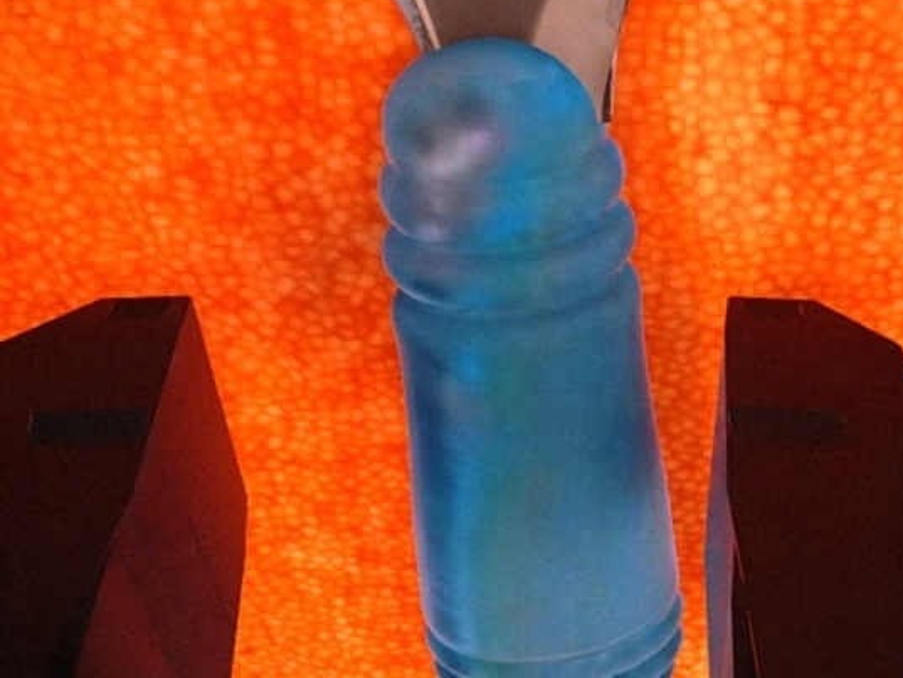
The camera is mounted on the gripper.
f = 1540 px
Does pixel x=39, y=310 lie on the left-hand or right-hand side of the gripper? left
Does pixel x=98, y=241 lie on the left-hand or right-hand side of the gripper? left
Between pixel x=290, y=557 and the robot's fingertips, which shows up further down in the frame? pixel x=290, y=557
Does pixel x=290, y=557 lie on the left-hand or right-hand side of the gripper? left
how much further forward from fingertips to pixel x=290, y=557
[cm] 1.4 centimetres
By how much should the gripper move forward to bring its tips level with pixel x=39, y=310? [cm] 1.4 centimetres
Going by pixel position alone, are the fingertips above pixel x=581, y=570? yes
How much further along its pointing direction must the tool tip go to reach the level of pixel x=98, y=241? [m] 0.015 metres
